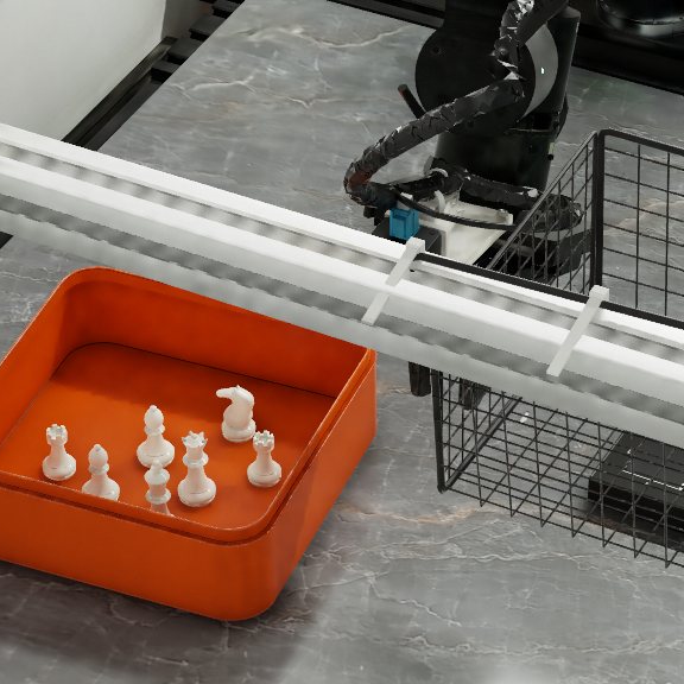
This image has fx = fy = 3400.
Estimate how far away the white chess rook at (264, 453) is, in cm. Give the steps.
True span ≈ 3.0 cm
Edges: (264, 431), (264, 486)
Span in the image = 486 - 431 = 55 px
Depth = focal length * true span / span in the image = 3400 * 3.0 / 55 = 185.5 cm
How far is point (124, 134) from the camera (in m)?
2.078
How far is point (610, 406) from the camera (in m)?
1.223
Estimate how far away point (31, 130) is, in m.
2.128
